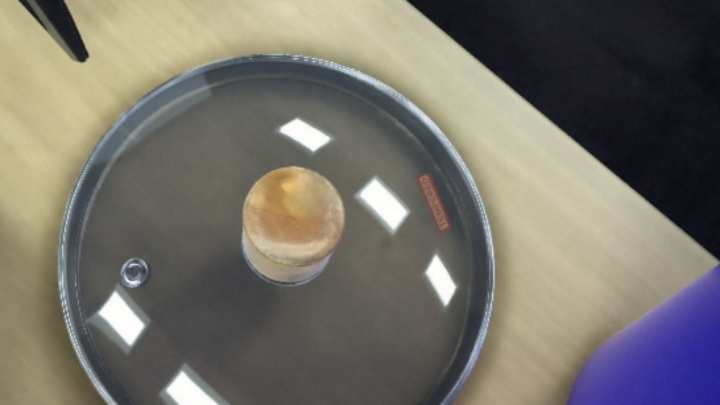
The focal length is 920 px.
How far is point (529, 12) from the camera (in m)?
1.32
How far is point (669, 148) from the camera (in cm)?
125.8
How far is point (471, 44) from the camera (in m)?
1.28
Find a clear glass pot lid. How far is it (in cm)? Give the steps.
Position in the image: (359, 286)
Opposite edges: (59, 235), (491, 235)
Span in the image = 491 - 59 = 432 px
Real span ~ 17.0 cm
Depth = focal length * real span / span in the image = 920 * 17.0 / 432 = 36.2 cm
